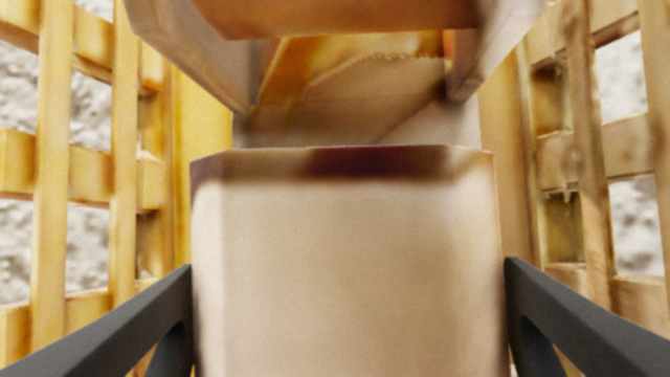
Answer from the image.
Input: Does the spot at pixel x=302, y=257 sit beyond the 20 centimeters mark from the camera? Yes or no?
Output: no
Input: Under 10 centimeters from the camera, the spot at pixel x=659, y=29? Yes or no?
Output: no
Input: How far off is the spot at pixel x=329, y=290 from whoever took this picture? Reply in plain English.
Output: Approximately 9 centimeters.
